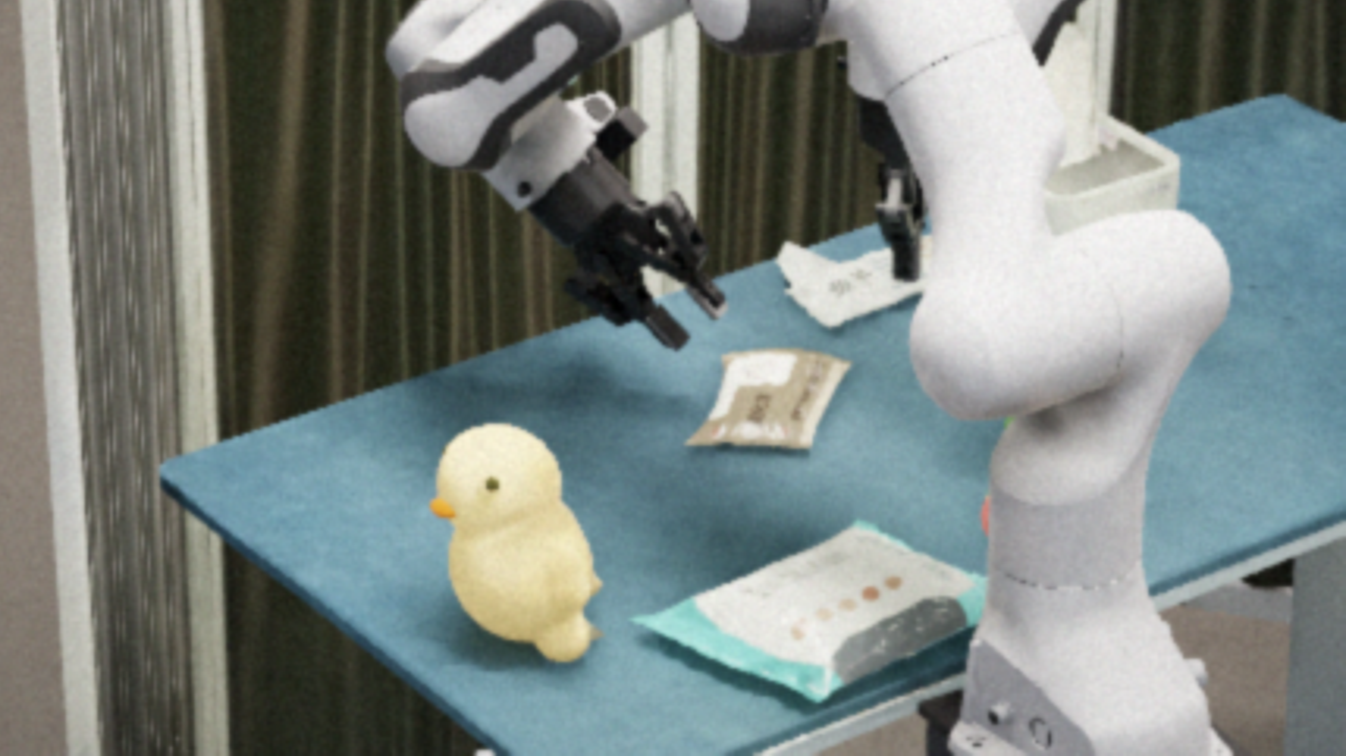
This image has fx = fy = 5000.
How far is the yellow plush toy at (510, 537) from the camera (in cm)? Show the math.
Actual size ≈ 18.2 cm
Edges: (471, 430), (554, 658)
Size in the image = sqrt((554 - 471)^2 + (658 - 430)^2) = 243 px
Depth = focal length * actual size / size in the image = 5000 * 18.2 / 243 = 374.5 cm
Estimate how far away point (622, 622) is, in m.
3.810
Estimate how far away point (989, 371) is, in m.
3.442
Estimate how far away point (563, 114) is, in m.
4.034
